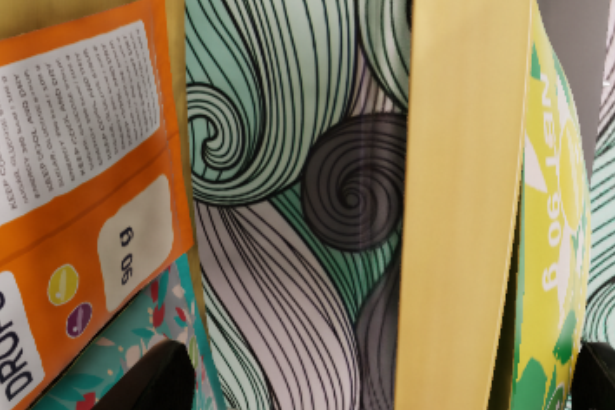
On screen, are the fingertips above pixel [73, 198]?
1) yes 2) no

2

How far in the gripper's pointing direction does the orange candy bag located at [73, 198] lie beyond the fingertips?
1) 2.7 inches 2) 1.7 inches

1

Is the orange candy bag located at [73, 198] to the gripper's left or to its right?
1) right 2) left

2

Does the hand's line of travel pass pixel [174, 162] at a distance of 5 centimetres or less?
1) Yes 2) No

2

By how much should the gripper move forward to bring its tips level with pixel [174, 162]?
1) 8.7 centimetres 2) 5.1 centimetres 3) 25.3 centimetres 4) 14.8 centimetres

4

